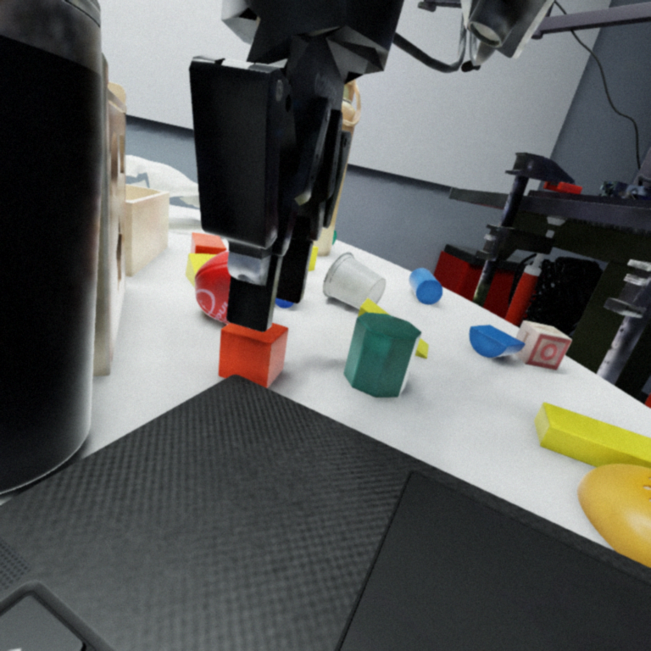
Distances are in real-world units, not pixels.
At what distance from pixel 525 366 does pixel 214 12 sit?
5.459 feet

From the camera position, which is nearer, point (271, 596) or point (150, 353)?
point (271, 596)

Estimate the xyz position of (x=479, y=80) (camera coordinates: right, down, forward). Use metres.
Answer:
(0.679, -1.083, 1.667)

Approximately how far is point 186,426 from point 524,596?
0.410 feet

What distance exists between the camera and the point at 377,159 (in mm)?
1705

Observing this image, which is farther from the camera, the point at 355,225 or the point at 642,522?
the point at 355,225

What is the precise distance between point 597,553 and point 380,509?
7.7cm

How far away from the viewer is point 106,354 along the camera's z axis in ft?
0.615

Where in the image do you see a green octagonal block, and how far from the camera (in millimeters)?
(377,364), 218 millimeters

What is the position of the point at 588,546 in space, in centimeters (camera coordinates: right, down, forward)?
(9.2, 7.8, 13.3)

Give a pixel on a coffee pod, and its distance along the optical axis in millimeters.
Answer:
[350,278], 353 millimeters

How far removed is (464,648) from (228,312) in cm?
14.9

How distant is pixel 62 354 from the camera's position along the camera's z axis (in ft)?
0.387

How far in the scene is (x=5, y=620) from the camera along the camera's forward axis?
0.266ft

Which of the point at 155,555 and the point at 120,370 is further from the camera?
the point at 120,370

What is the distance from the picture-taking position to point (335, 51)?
158 millimetres

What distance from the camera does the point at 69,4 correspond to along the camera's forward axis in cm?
8.9

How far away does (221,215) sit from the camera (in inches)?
5.50

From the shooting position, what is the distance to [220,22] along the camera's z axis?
1379mm

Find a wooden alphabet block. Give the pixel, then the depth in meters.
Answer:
(544,341), 0.315 meters

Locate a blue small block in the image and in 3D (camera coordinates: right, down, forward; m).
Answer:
(479,340), at (0.132, 0.013, 0.323)
